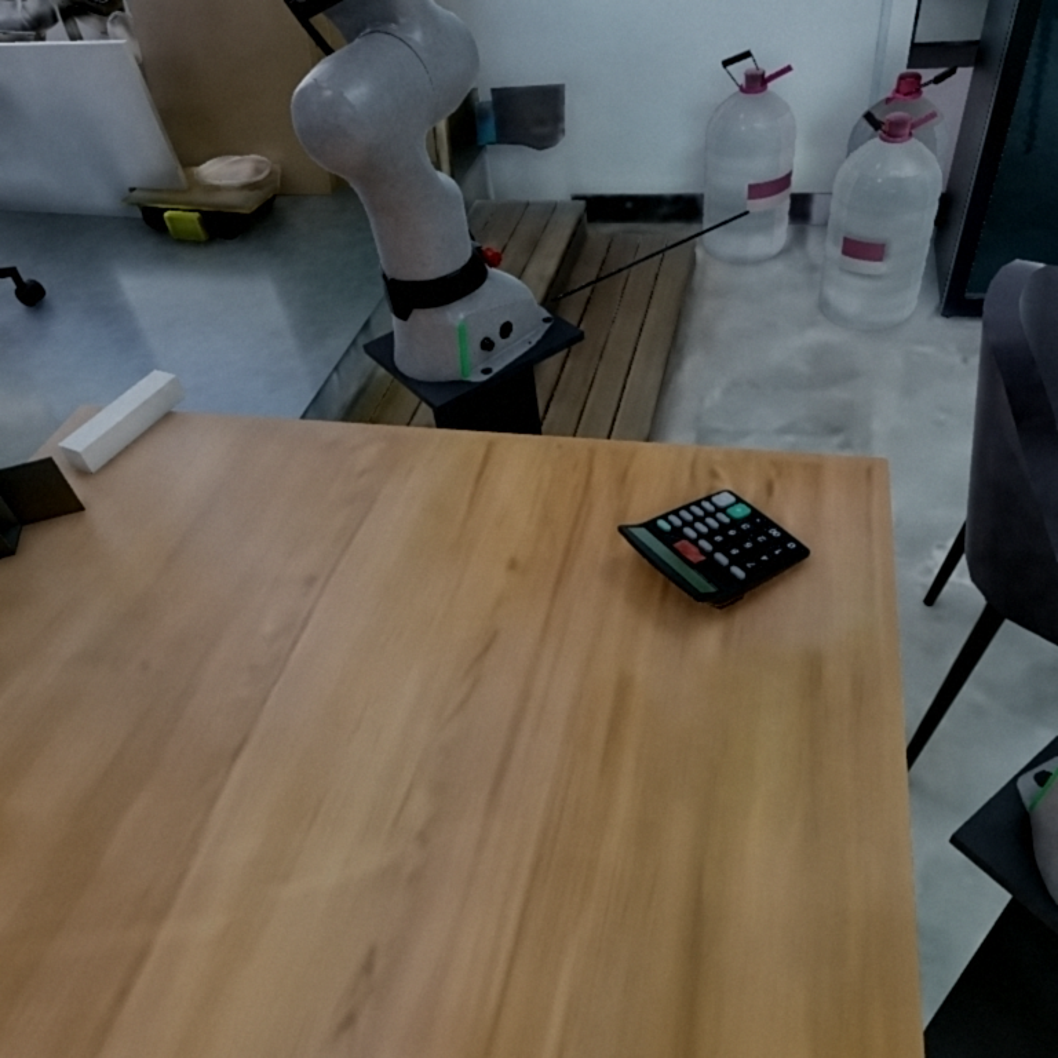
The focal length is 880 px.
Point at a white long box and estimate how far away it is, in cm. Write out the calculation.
Pixel: (128, 419)
Edges: (69, 464), (178, 379)
Apparent size = √((178 − 69)² + (464 − 379)²) = 138 px
Physical size ≈ 17.2 cm
Depth = focal length × physical size / apparent size = 880 × 17.2 / 138 = 109.7 cm
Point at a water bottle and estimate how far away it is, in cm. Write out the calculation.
Pixel: (766, 152)
Edges: (705, 153), (793, 158)
Apparent size = √((793 − 705)² + (158 − 153)²) = 88 px
Physical size ≈ 25.0 cm
Depth = focal length × physical size / apparent size = 880 × 25.0 / 88 = 250.0 cm
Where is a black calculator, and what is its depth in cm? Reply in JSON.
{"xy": [697, 543], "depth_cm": 83.3}
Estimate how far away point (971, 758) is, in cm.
148.7
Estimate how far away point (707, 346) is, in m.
2.435
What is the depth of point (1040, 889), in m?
0.594
